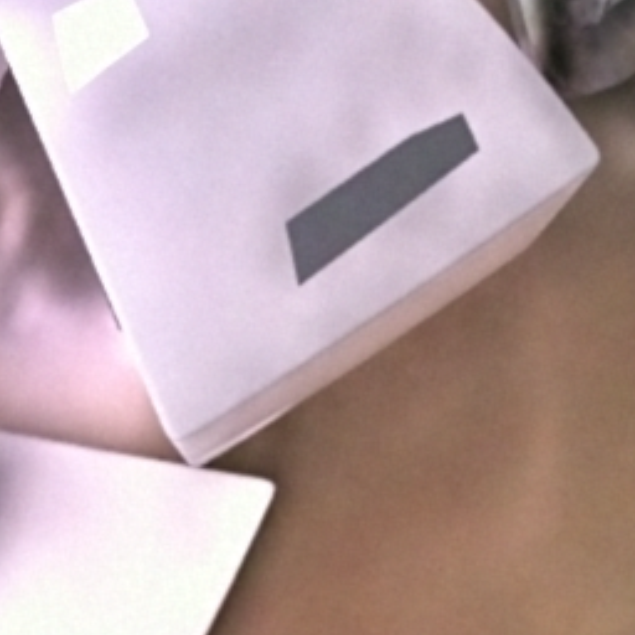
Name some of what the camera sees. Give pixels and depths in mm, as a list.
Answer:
- box lid (73, 551): 132 mm
- small box (259, 239): 115 mm

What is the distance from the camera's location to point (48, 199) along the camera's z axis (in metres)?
0.155

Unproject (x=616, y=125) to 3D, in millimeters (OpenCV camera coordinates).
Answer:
(78, -48, 181)

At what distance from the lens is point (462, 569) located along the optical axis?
14.5cm

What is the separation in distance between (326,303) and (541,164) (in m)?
0.047

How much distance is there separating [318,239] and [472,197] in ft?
0.090

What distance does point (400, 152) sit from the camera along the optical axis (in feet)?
0.401

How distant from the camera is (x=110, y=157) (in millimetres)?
115

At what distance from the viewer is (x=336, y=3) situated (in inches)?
5.11

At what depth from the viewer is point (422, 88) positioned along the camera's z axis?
127mm

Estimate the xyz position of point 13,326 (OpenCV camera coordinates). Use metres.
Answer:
(-0.062, 0.002, 0.146)

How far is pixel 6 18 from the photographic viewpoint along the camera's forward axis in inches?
4.75

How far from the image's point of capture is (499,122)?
0.127 metres

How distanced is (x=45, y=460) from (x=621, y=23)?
17.2cm
